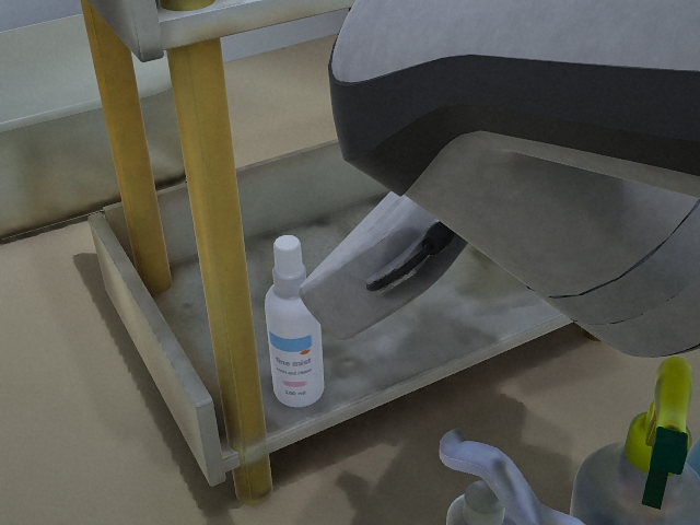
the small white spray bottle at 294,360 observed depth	59 centimetres
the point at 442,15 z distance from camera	24 centimetres
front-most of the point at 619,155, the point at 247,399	the point at 619,155
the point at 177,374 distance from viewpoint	57 centimetres
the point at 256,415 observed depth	58 centimetres
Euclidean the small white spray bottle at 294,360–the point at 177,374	8 centimetres
